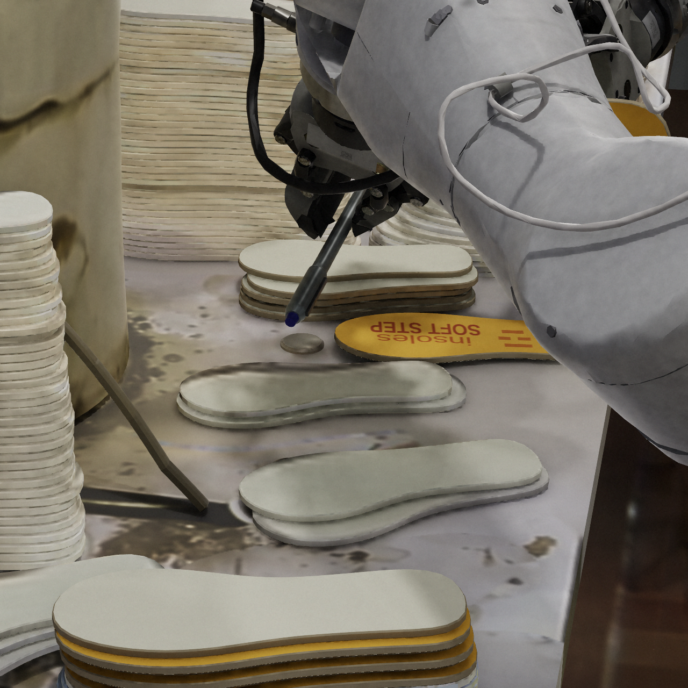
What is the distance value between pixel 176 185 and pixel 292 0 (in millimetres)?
536

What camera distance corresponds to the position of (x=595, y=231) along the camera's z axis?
0.91 metres

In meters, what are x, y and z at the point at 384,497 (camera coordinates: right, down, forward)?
(0.022, 0.085, 1.323)

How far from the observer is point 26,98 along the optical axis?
1323 millimetres

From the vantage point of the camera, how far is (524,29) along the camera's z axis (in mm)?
1042

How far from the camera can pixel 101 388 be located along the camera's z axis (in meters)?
1.43

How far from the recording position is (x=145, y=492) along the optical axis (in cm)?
134.3

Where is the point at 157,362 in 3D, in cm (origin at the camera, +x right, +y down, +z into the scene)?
(-11.6, 1.2, 149.8)

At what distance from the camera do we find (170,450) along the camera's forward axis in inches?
54.72

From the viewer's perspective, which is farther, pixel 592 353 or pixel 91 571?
pixel 91 571

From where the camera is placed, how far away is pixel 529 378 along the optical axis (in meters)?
1.49

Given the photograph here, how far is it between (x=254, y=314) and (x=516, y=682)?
0.46m

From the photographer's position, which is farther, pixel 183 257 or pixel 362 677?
pixel 183 257

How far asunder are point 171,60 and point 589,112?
627 millimetres

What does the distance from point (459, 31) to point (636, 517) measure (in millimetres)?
2041

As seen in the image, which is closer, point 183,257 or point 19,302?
point 19,302

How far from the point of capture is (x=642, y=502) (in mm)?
3065

